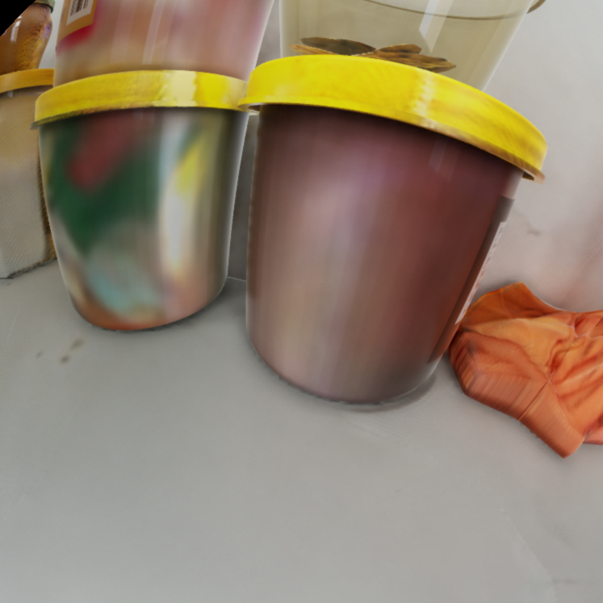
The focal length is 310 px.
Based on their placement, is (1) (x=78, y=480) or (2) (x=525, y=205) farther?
(2) (x=525, y=205)

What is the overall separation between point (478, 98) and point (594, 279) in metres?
0.242

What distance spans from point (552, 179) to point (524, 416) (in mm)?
174

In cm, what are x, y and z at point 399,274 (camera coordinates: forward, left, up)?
(10.0, -3.3, 1.0)

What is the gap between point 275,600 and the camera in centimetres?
6.3

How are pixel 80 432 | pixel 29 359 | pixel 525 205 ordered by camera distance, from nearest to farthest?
pixel 80 432, pixel 29 359, pixel 525 205

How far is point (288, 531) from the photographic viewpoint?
0.281 feet

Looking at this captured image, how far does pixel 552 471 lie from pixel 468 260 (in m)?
0.125

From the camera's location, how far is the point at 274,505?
0.094 meters

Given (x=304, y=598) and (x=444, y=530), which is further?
(x=444, y=530)

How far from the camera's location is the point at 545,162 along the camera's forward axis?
159 millimetres

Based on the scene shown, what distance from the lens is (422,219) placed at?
0.089 meters

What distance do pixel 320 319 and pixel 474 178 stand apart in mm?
75

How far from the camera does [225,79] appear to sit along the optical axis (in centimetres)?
11.8

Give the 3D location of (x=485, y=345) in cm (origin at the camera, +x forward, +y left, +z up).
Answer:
(15.2, -10.5, -2.4)

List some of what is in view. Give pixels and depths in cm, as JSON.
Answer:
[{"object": "yellow-lidded tub", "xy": [118, 260], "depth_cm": 13.7}, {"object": "orange cloth", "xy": [561, 369], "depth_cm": 12.6}]

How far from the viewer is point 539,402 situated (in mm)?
123

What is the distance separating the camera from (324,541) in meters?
0.083
